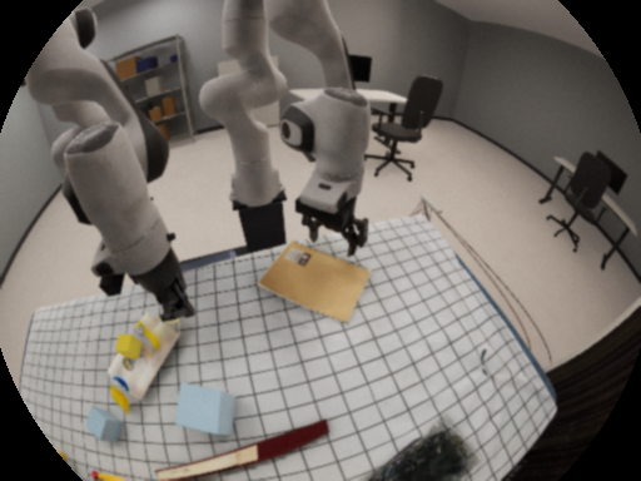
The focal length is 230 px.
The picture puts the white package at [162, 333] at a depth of 33.7cm.
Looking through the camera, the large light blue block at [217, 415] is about 23.7cm away.
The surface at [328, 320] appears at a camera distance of 43.4cm.
